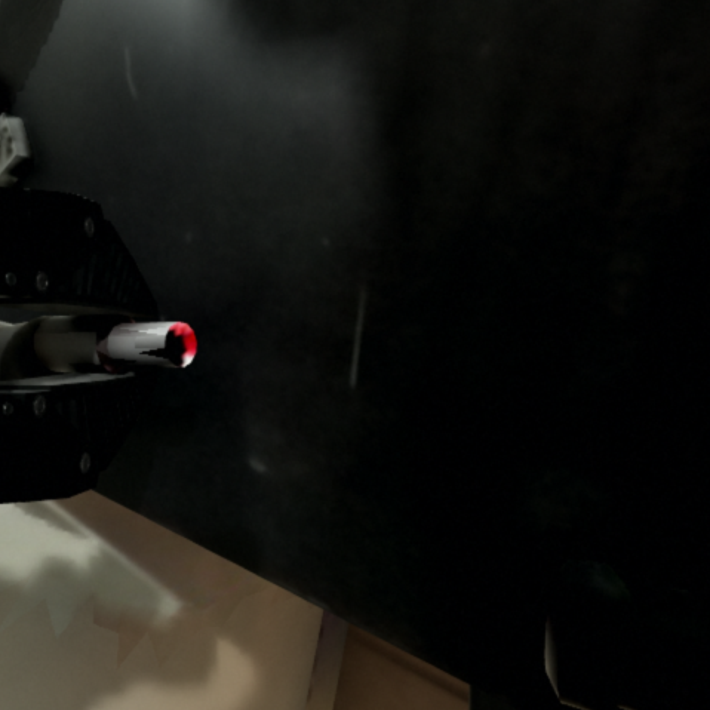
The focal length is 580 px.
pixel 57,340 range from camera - 181 mm
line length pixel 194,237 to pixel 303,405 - 85 mm
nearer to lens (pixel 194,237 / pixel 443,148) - pixel 443,148
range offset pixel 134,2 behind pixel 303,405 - 39 mm
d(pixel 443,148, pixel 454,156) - 5 mm
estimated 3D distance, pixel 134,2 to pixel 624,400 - 260 mm
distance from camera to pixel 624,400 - 164 mm
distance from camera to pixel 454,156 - 184 mm
